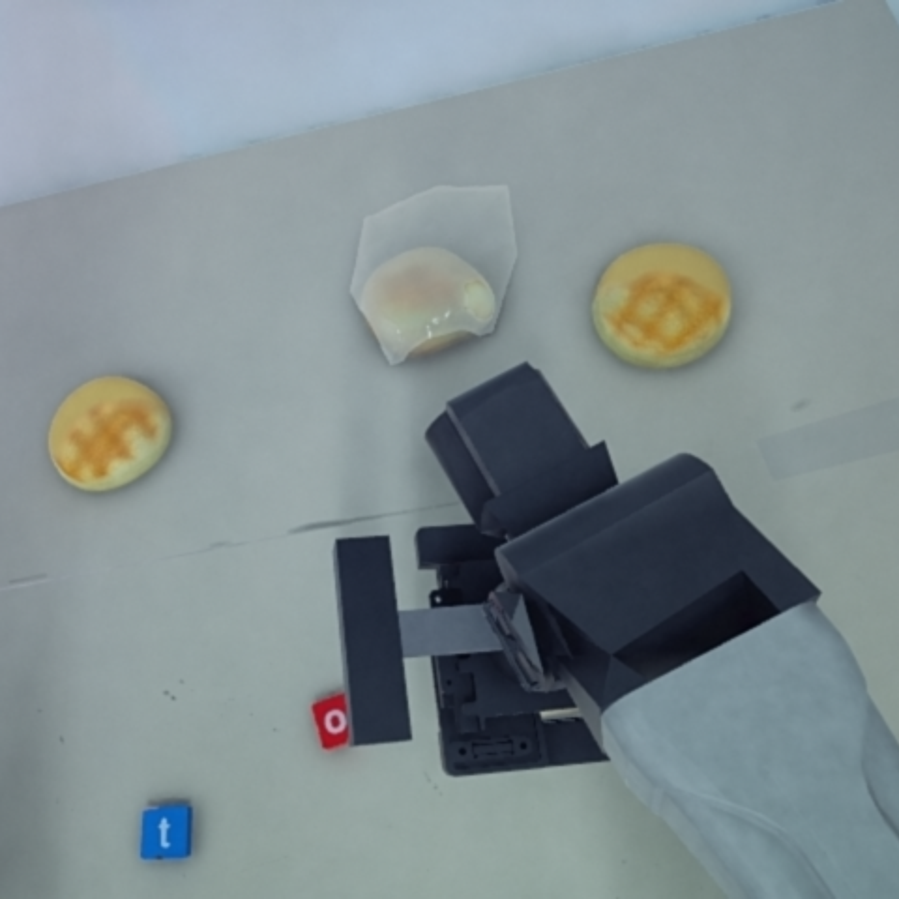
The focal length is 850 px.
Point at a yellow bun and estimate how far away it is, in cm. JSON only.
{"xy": [671, 315], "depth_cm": 60.1}
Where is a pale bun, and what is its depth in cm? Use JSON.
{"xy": [433, 272], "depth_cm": 65.2}
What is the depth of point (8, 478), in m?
0.704
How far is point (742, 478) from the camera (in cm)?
58.2
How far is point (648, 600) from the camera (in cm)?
23.7
